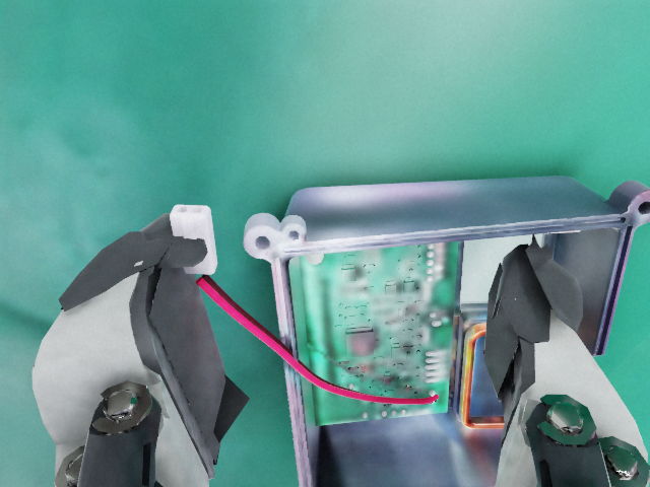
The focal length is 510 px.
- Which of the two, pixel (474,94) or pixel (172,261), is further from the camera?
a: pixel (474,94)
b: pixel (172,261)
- a: pixel (474,94)
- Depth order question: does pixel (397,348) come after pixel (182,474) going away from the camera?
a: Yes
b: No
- a: Yes
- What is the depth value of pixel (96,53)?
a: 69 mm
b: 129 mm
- b: 129 mm
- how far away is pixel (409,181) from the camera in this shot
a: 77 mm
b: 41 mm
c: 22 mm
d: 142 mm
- d: 142 mm
